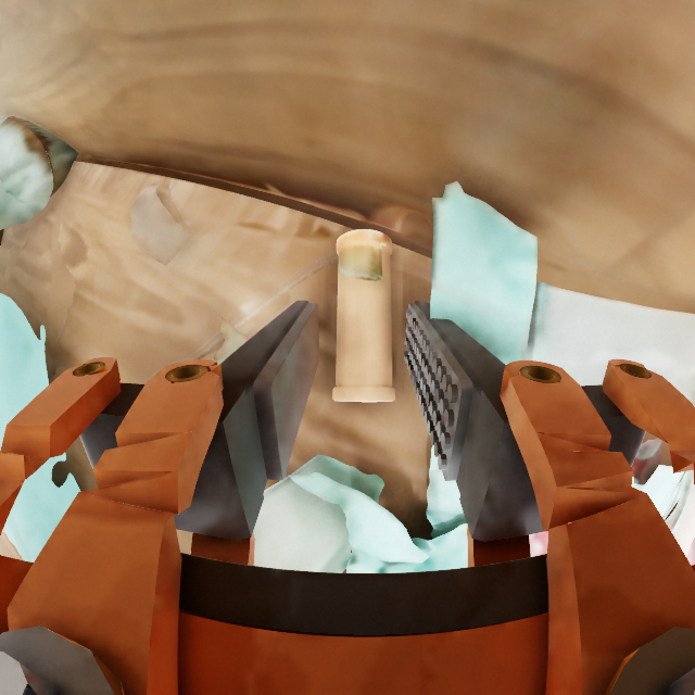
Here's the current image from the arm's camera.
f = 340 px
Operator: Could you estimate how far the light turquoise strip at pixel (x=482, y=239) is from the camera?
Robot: The camera is 0.085 metres from the light turquoise strip at pixel (x=482, y=239).
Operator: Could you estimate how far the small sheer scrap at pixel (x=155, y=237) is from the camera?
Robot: The camera is 0.148 metres from the small sheer scrap at pixel (x=155, y=237).
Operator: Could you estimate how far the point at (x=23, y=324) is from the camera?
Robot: The camera is 0.127 metres from the point at (x=23, y=324).
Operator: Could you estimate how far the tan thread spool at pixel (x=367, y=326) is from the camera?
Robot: The camera is 0.108 metres from the tan thread spool at pixel (x=367, y=326).
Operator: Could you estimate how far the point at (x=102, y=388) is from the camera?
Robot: The camera is 0.040 metres from the point at (x=102, y=388).
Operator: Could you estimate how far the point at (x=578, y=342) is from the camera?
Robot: The camera is 0.093 metres from the point at (x=578, y=342).
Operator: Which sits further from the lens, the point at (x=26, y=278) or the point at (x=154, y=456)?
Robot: The point at (x=26, y=278) is more distant.
